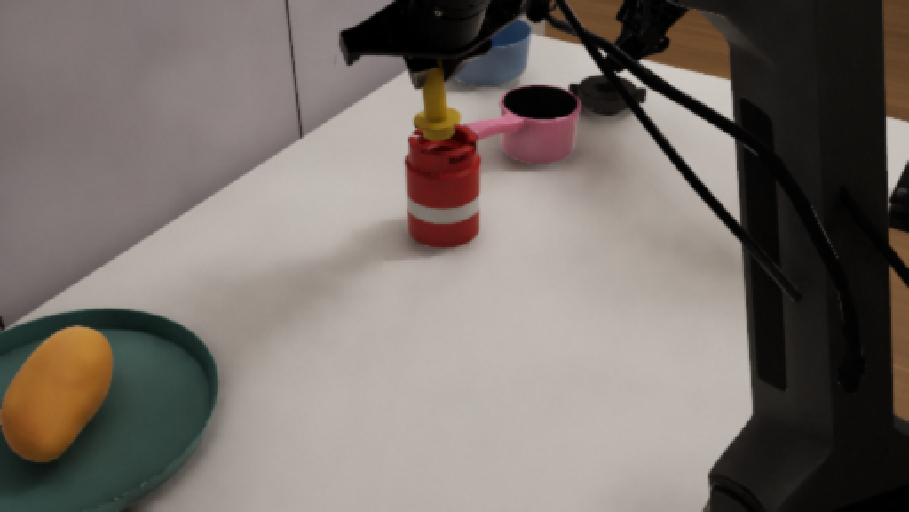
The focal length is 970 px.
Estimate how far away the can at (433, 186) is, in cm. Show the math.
Physical span ≈ 6.8 cm
Edge pixels: (407, 186), (481, 186)
Apparent span = 481 - 407 = 74 px
Distance from the camera = focal length × physical span / apparent span = 970 × 6.8 / 74 = 89.1 cm
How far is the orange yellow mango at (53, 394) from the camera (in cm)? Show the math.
Physical span ≈ 10.8 cm
Edge pixels: (12, 447), (102, 334)
Apparent span = √((102 - 12)² + (447 - 334)²) = 144 px
Distance from the camera = focal length × physical span / apparent span = 970 × 10.8 / 144 = 72.8 cm
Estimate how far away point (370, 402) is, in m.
0.750
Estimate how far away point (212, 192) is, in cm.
101.1
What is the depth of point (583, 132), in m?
1.104
